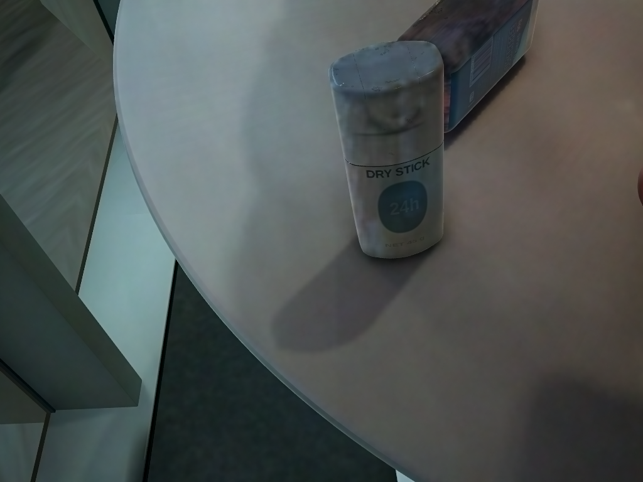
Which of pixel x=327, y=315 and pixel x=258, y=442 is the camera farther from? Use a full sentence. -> Ranking pixel x=327, y=315 and pixel x=258, y=442 by depth, the farther comes out as pixel x=258, y=442.
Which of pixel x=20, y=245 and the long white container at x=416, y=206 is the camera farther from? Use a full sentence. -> Ranking pixel x=20, y=245 and the long white container at x=416, y=206 by depth, the farther comes out as pixel x=20, y=245.
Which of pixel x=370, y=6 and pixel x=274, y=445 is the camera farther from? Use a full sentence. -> Ranking pixel x=370, y=6 and pixel x=274, y=445 by depth, the farther comes out as pixel x=274, y=445.
